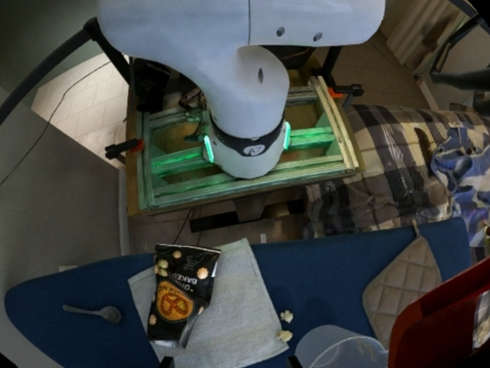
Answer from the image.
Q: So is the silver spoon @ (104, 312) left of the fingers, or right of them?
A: left
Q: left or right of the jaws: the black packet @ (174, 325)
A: left
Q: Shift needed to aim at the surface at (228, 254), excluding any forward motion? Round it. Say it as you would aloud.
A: zero centimetres left, eight centimetres up
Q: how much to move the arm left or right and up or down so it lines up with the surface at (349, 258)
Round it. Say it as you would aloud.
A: twenty-two centimetres right, six centimetres up
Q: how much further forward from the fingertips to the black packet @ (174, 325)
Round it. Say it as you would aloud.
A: eleven centimetres
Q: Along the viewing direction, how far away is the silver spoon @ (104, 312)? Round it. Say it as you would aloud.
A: thirty-five centimetres
